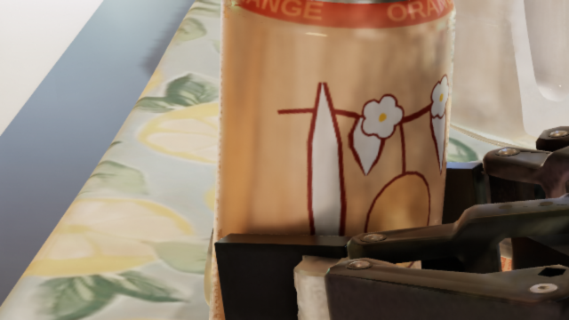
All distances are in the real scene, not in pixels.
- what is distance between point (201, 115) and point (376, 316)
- 42.1 cm
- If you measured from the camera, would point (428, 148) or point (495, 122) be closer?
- point (428, 148)
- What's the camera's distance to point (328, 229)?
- 44.5 cm
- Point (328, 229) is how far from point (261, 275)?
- 1.9 cm
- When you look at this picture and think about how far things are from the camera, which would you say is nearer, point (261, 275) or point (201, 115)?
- point (261, 275)
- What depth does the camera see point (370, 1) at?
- 43.0 cm
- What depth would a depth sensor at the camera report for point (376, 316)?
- 39.6 cm
